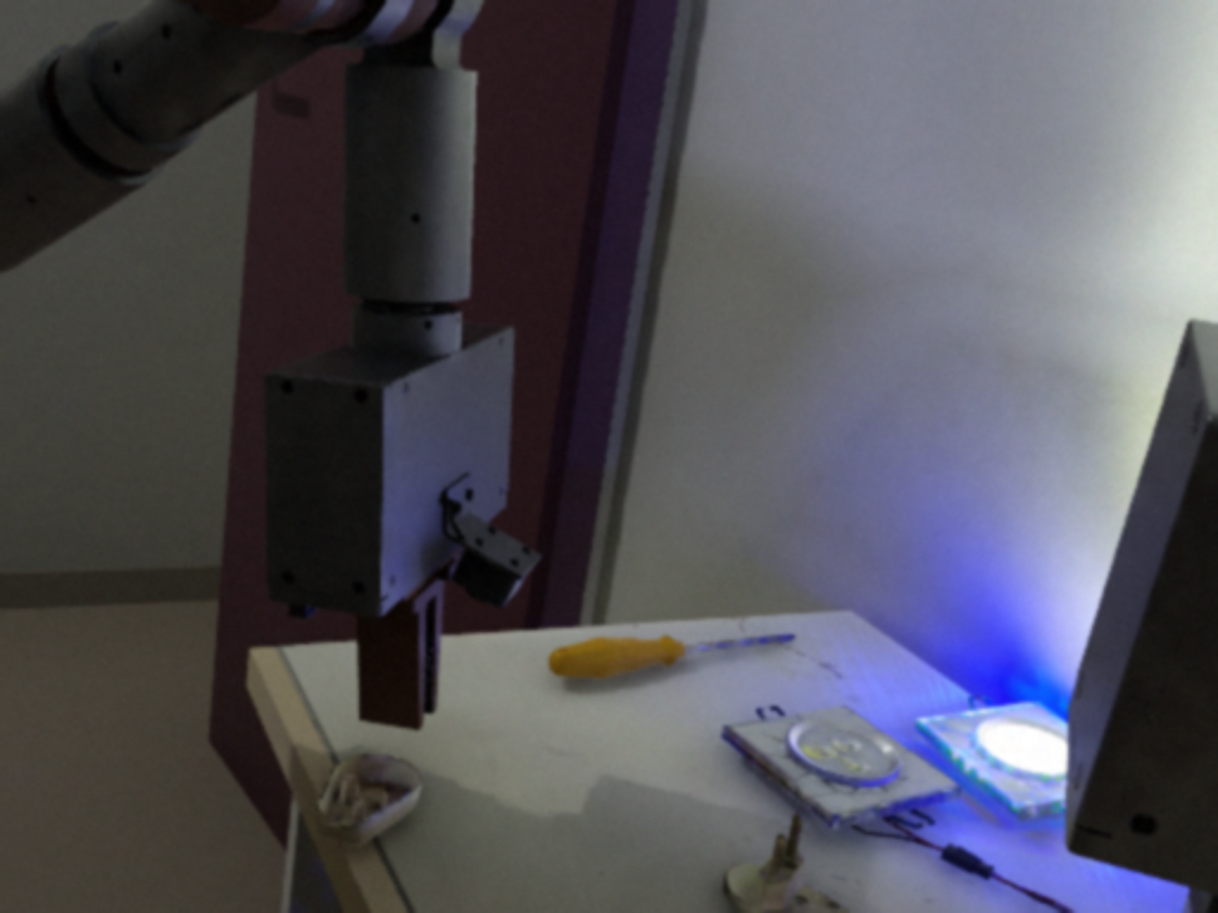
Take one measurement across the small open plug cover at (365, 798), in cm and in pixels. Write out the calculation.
Physical size ≈ 3.6 cm
Edge pixels: (325, 785), (407, 813)
Apparent size = √((407 − 325)² + (813 − 785)²) = 87 px
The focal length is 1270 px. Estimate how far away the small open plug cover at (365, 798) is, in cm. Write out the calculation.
Depth = focal length × physical size / apparent size = 1270 × 3.6 / 87 = 52.6 cm
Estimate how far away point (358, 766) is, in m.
0.55
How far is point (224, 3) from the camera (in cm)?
38.9
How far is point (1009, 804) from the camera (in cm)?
60.5
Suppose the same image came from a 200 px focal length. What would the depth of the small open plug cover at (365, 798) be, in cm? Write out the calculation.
Depth = focal length × physical size / apparent size = 200 × 3.6 / 87 = 8.3 cm
